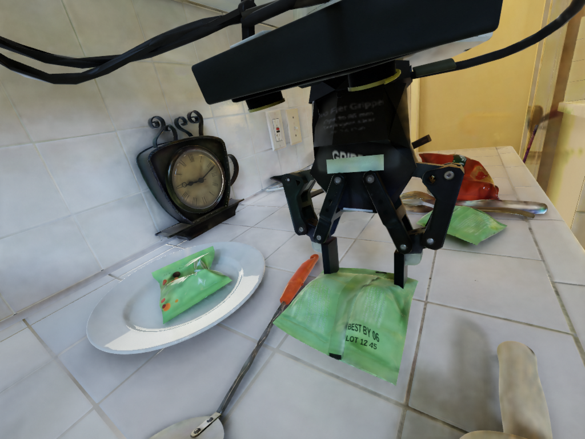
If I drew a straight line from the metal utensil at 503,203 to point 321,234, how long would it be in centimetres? approx. 35.3 cm
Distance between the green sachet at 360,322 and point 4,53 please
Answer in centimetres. approx. 53.3 cm
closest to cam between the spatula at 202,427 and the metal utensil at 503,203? the spatula
